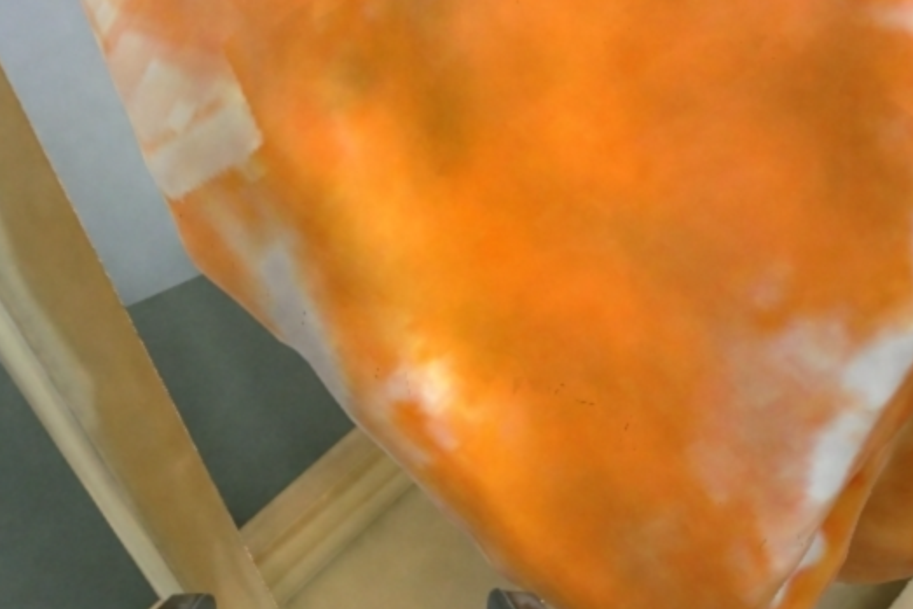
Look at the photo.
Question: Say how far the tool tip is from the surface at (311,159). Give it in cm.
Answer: 13.1 cm.

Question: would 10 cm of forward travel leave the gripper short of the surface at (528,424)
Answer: No.

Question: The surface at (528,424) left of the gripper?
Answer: No.

